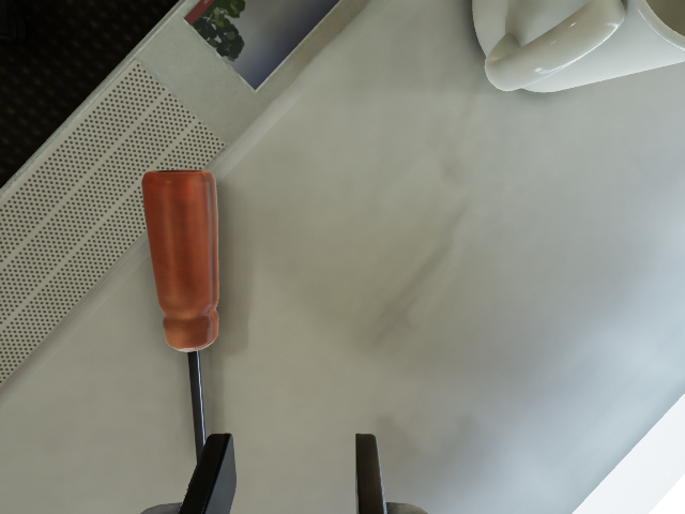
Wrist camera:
the red screwdriver at pixel (177, 278) depth (from camera) (inches): 8
pixel (379, 511) depth (from camera) (inches): 4
pixel (14, 137) depth (from camera) (inches): 35
